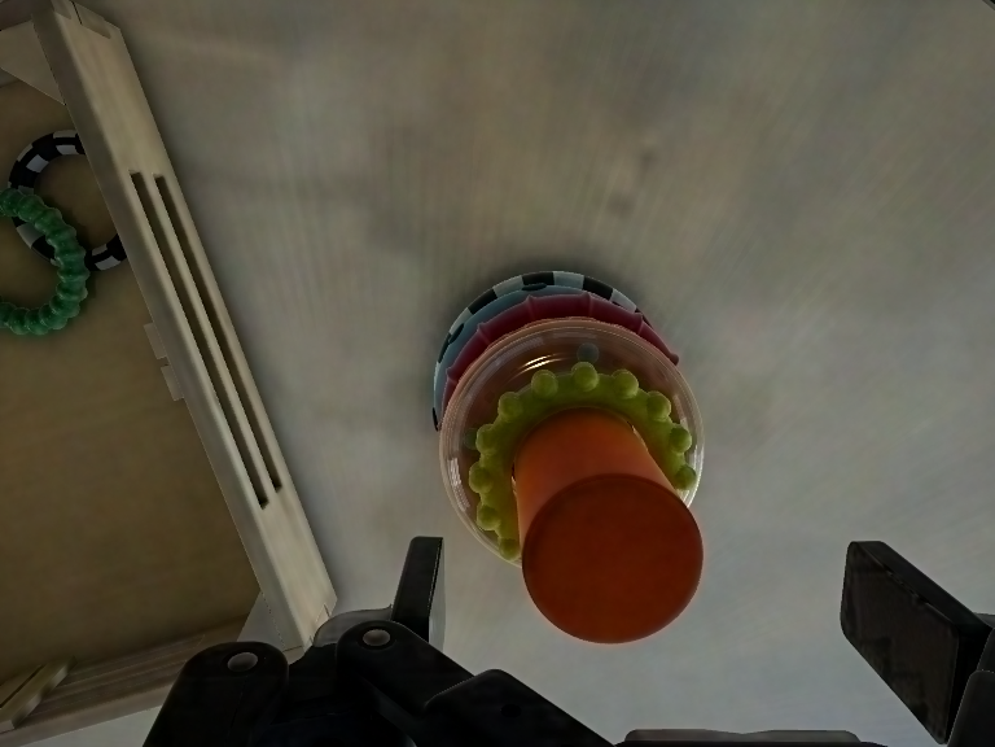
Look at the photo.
The left-right offset of the checkered ring at (70, 143) with respect to the end effector is 213mm left.
Only counting the approach direction, the checkered ring at (70, 143) is forward of the fingertip plane by 167mm.
Relative to the jaws, the side-to-side position of the green ring at (11, 318) is 246mm left.
The arm's lateral step to align the jaws with the lime green ring at (491, 441) is 33mm left.
The lateral correction needed for the spot at (58, 179) is to the left.
The off-center distance of the spot at (908, 237) from the gripper centerline is 158mm right.
In the left-right direction, the spot at (232, 62) is displaced from the claw by 146mm left.
The camera is separated from the green ring at (11, 318) by 322mm.
